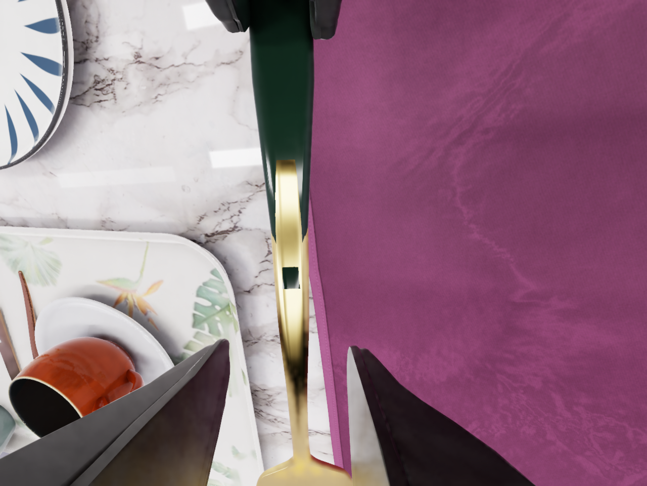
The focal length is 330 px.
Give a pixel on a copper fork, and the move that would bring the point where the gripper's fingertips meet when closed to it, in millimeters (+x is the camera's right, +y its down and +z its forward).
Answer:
[31, 324], offset (-274, 33, 226)

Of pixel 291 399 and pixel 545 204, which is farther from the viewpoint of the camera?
pixel 545 204

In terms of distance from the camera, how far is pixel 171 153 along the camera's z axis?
9.06 inches

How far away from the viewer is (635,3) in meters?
0.144

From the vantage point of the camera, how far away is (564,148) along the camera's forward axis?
169 millimetres

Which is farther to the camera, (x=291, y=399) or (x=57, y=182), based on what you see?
(x=57, y=182)

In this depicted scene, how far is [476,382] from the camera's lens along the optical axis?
0.233 m

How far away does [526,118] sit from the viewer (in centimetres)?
16.9

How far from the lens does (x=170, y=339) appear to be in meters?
0.291

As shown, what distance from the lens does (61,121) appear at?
243 mm

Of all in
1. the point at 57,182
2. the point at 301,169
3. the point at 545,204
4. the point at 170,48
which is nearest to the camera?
the point at 301,169

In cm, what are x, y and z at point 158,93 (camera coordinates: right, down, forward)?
(-10.6, -9.7, 21.6)

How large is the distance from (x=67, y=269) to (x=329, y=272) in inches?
9.27

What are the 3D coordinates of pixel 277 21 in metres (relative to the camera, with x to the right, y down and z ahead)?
(-0.011, -0.051, 0.077)

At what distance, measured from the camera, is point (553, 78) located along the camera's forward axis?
16.0 cm

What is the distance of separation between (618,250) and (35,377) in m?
0.385

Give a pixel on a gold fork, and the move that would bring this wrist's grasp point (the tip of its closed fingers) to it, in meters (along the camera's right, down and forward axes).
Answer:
[275,56], offset (-0.001, -0.089, -0.021)

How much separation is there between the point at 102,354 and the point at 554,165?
0.341 metres

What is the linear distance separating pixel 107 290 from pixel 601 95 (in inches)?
14.20
